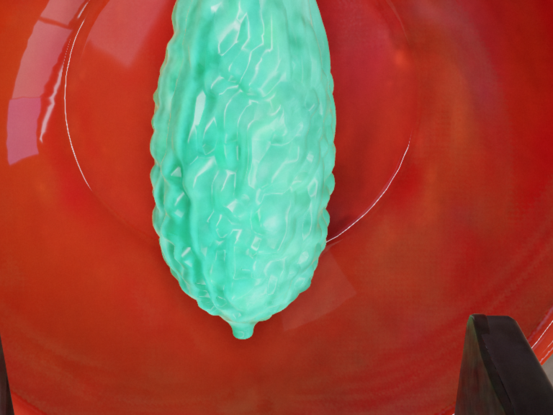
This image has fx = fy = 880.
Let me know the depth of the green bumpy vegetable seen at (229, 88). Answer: 178 mm
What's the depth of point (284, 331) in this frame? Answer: 232 mm
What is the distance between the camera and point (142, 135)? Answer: 223 mm
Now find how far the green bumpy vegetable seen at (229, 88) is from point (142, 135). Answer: 51 mm
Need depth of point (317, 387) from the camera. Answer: 220 mm
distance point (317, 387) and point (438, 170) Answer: 62 mm
